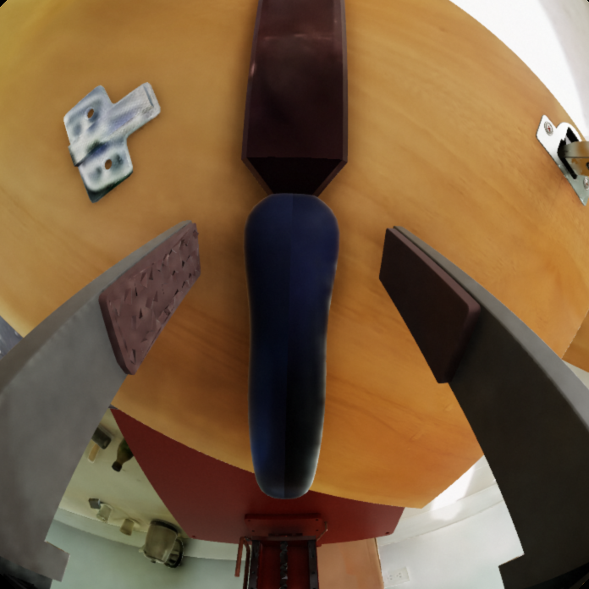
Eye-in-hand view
Which is farther away in this picture, the hinge mounting plate near [126, 116] or the container near [156, 535]?
the container
From where the camera stands, is the chisel near [287, 318] or the surface at [575, 342] closer?
the chisel near [287, 318]
Range to the surface at [508, 67]?
8.3 cm
Camera distance of the surface at [367, 189]?
10.7 cm
What's the distance from my viewpoint to the surface at [349, 361]?
13.1 cm
dist the container near [156, 535] to the chisel near [287, 318]?
155.2 cm
